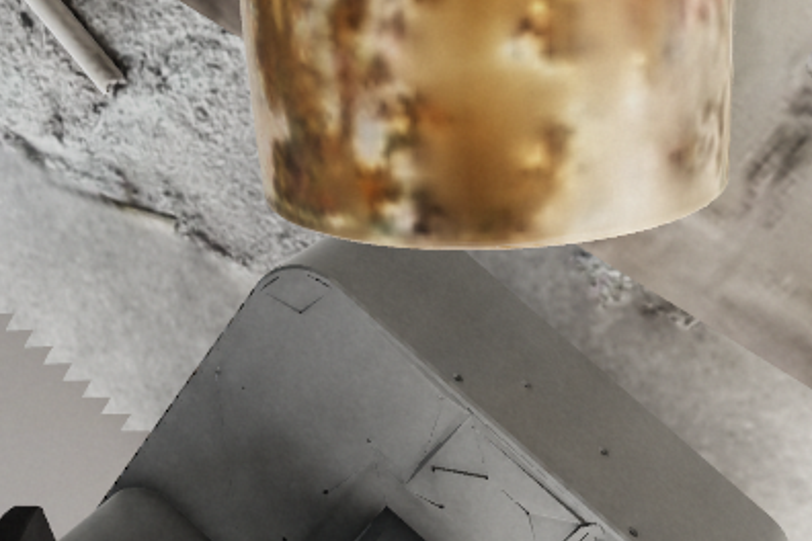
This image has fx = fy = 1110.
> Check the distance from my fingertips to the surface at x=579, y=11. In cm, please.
7.4cm.
